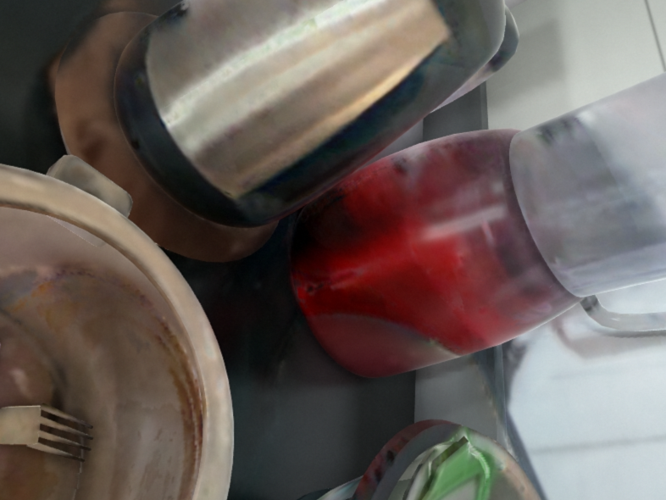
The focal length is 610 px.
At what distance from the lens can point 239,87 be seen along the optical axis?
1.247 ft

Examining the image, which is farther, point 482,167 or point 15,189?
point 482,167

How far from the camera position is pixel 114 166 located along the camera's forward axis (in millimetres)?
428

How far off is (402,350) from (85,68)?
34.4cm

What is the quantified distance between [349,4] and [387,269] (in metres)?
0.237

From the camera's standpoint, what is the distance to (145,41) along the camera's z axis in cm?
42.1

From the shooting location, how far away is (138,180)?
1.443 ft

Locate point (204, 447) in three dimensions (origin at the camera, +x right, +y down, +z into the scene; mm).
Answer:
(-57, 88, 273)

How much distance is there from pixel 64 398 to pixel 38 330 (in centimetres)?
4.5

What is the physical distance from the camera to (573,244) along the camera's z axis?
460 millimetres

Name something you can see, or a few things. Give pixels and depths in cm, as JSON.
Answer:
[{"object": "steel kettle", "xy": [363, 46], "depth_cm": 34.5}, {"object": "fork", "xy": [2, 420], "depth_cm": 34.4}]

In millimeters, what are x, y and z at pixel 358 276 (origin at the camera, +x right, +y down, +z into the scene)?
(23, 23, 528)

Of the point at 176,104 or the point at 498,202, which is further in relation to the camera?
the point at 498,202

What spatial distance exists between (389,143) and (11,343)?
0.876 ft

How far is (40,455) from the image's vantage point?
14.15 inches

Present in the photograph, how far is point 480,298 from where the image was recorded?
511 millimetres

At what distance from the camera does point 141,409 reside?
13.51 inches

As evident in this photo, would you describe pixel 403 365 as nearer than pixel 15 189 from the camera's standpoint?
No
